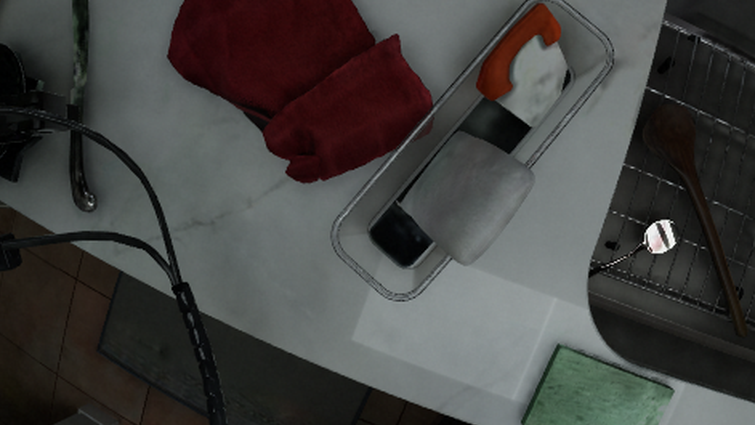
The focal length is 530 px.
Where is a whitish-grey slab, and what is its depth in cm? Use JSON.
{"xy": [470, 191], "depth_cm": 31.0}
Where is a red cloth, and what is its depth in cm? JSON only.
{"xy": [292, 84], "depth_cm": 37.5}
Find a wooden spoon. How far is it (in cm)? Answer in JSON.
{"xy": [667, 140], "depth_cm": 56.9}
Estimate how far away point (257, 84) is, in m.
0.375
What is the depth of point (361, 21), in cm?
39.0
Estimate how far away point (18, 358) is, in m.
1.480
